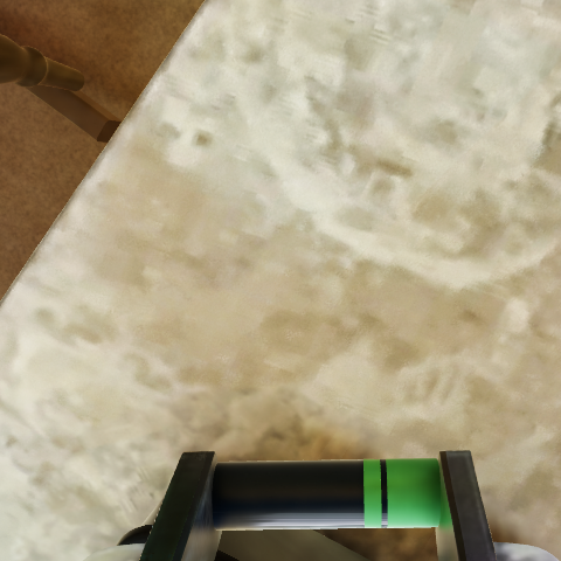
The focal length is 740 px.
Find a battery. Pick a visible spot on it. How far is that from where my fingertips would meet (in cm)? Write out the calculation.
Where the fingertips would meet: at (327, 480), depth: about 16.3 cm
Battery: at (297, 497), depth: about 15.2 cm
Forward = object depth - fingertip depth = 15.2 - 16.3 = -1.1 cm
Right of the fingertips: about -0.6 cm
Down from the fingertips: about 0.0 cm
Distance = sqrt(forward^2 + right^2 + down^2) = sqrt((-1.1)^2 + (-0.6)^2 + 0.0^2) = 1.3 cm
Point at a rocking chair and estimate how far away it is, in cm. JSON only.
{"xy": [20, 60], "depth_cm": 57.0}
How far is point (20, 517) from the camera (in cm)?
26.0
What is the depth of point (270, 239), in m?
0.23
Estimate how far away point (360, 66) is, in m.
0.21
